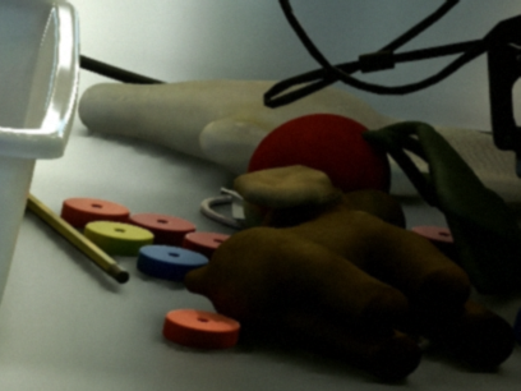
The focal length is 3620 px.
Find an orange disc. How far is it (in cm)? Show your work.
Location: (199, 335)
Endpoints: (163, 323), (237, 336)
Size in pixels = sqrt((237 - 163)^2 + (336 - 323)^2) = 75 px
True size: about 3.5 cm
Depth = focal length * true size / size in pixels = 3620 * 3.5 / 75 = 168.9 cm
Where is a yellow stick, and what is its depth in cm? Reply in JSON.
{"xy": [83, 244], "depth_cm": 183.2}
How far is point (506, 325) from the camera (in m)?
1.73
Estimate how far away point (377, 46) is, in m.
2.51
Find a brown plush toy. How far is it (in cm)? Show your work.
Location: (293, 270)
Endpoints: (231, 235), (511, 327)
Size in pixels = sqrt((511 - 231)^2 + (327 - 235)^2) = 295 px
True size: about 14.1 cm
Depth = focal length * true size / size in pixels = 3620 * 14.1 / 295 = 173.0 cm
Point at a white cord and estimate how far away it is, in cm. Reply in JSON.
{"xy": [225, 199], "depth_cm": 198.8}
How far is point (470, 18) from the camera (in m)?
2.67
